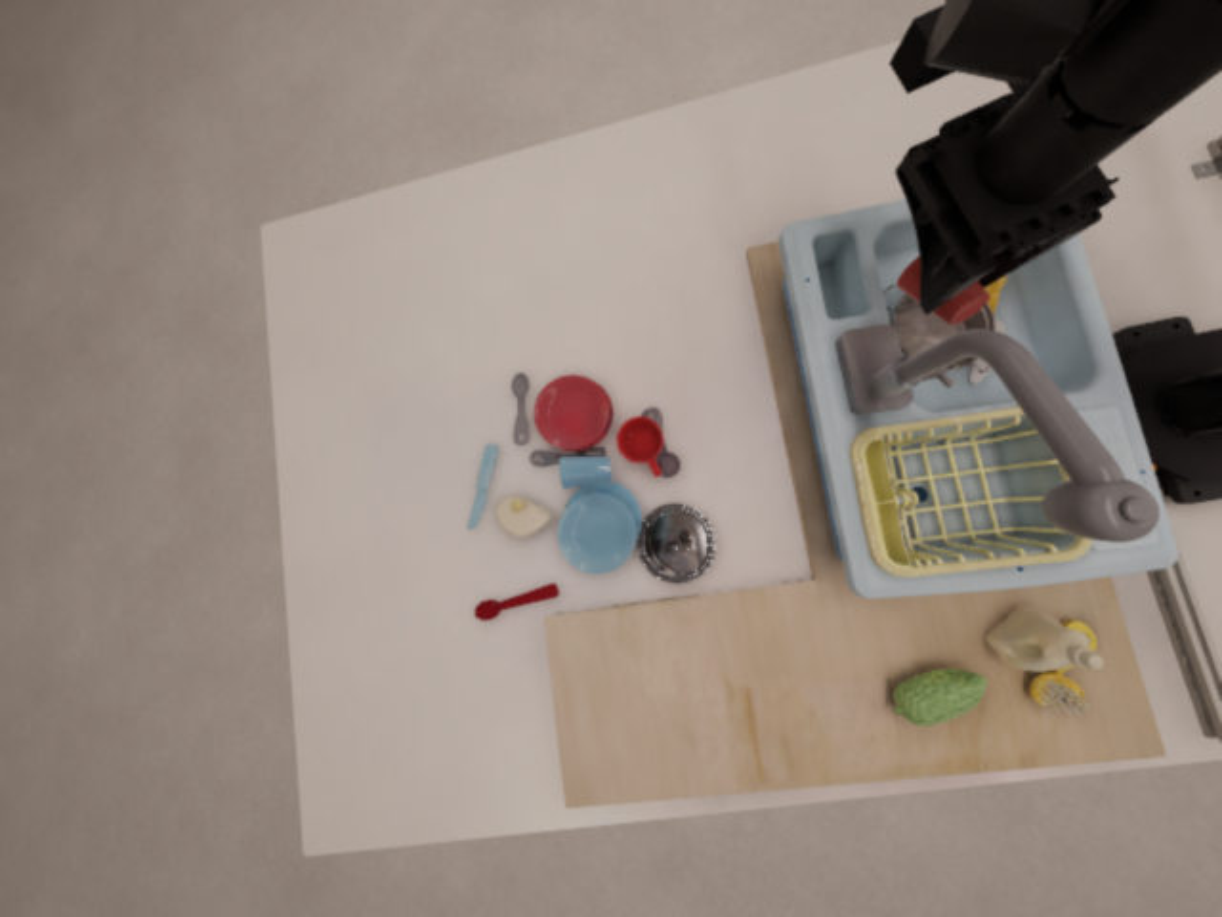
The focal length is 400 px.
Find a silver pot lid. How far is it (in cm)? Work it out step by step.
Position in the image: (686, 532)
Edge pixels: (636, 543), (716, 543)
Apparent span = 716 - 636 = 80 px
True span ≈ 9.7 cm
Depth = focal length · true span / apparent span = 400 · 9.7 / 80 = 48.5 cm
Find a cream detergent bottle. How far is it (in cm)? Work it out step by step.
Position in the image: (1032, 648)
Edge pixels: (1035, 672), (1058, 623)
Apparent span = √((1058 - 1035)² + (672 - 623)²) = 54 px
True span ≈ 5.3 cm
Depth = focal length · true span / apparent span = 400 · 5.3 / 54 = 39.3 cm
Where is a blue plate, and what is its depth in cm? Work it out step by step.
Position in the image: (596, 541)
Edge pixels: (568, 561), (626, 504)
Apparent span = √((626 - 568)² + (561 - 504)²) = 81 px
True span ≈ 10.0 cm
Depth = focal length · true span / apparent span = 400 · 10.0 / 81 = 49.4 cm
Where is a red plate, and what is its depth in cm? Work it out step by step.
Position in the image: (566, 404)
Edge pixels: (534, 411), (609, 411)
Apparent span = 609 - 534 = 75 px
True span ≈ 9.9 cm
Depth = focal length · true span / apparent span = 400 · 9.9 / 75 = 52.8 cm
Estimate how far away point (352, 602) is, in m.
0.550
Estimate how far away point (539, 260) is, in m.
0.574
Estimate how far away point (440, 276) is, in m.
0.591
